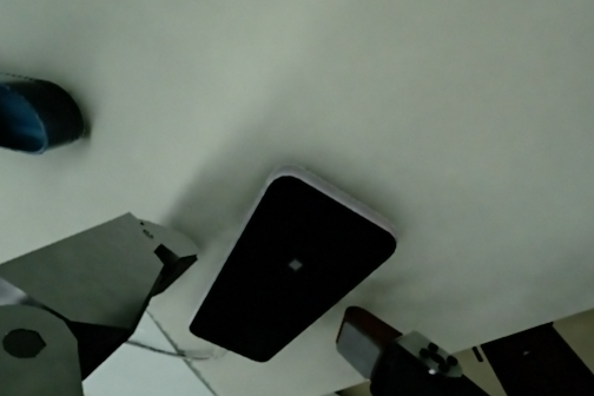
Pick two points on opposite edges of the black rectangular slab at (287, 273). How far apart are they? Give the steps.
Actual size ≈ 6.9 cm
Edges: (232, 242), (338, 301)
Size in pixels = √((338 − 232)² + (301 − 242)²) = 121 px
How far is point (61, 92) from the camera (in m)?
0.112
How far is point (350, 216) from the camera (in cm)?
11.1
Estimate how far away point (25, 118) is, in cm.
11.5
